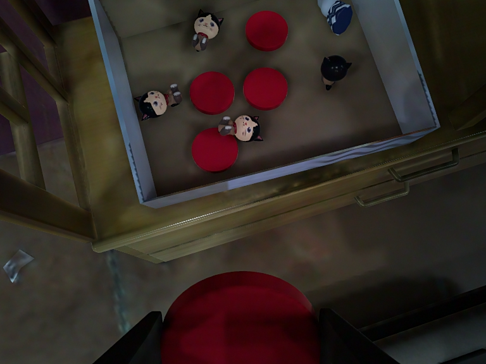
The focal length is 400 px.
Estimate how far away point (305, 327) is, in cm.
10.5
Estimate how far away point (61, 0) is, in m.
0.46
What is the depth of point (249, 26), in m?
0.41
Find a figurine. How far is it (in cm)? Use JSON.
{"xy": [152, 106], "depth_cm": 37.6}
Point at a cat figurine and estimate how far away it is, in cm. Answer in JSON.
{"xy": [334, 62], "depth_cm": 36.9}
